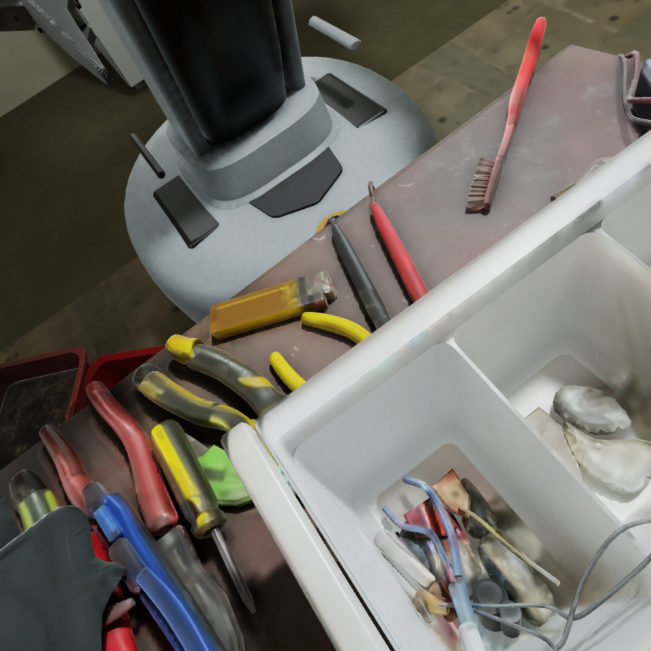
Who's closer to the camera, the yellow pliers located at (320,321) or point (104,239)?
Answer: yellow pliers located at (320,321)
From the camera, how far is the red brush located at (486,185) (m)?
Answer: 0.335
the depth at the red handled pliers located at (130,435) (m)?
Answer: 0.305
Estimate the distance between the camera and point (497,254). Measure in m.
Answer: 0.201
Range to point (614,471) (m)?
Answer: 0.228
Depth check: is point (454,110) in front of point (178,638) from the camera's point of view?
Answer: no
Would you say point (203,252) or point (362,213) is farther from the camera?
Answer: point (203,252)
